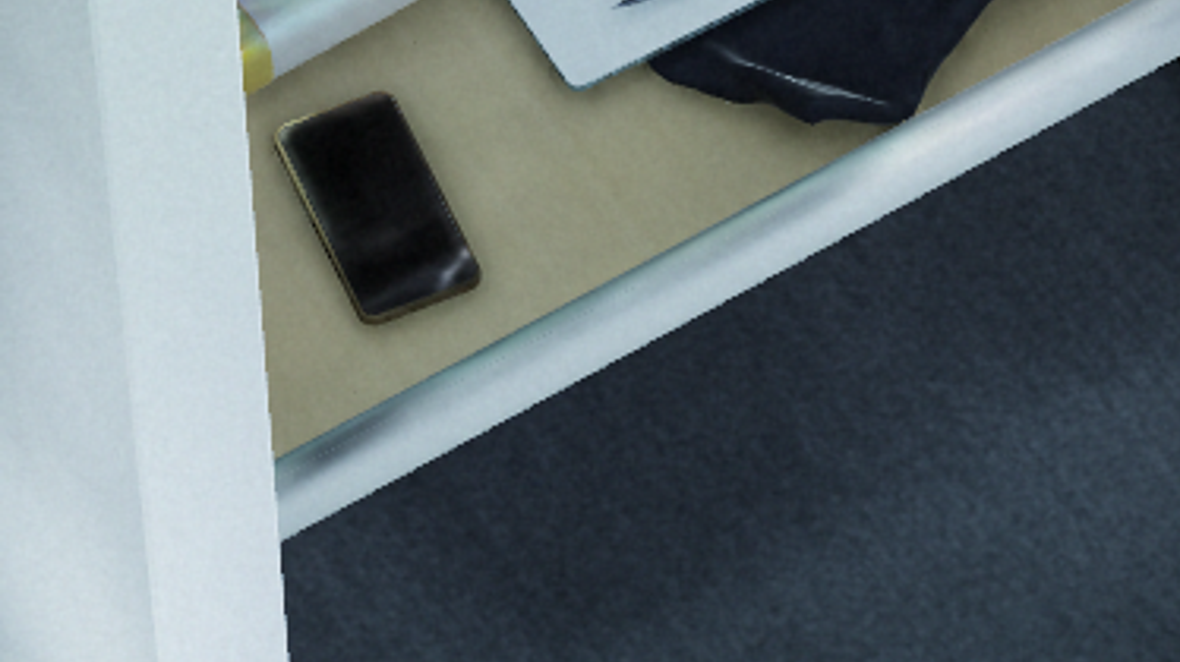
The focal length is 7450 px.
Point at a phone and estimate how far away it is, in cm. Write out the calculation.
Position in the image: (383, 272)
Opposite edges: (319, 236), (434, 179)
Size in the image = sqrt((434 - 319)**2 + (236 - 179)**2) = 128 px
Physical size ~ 7.7 cm
Distance from the camera = focal length * physical size / size in the image = 7450 * 7.7 / 128 = 448.2 cm
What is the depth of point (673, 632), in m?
5.012
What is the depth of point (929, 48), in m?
4.423
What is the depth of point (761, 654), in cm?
500.6
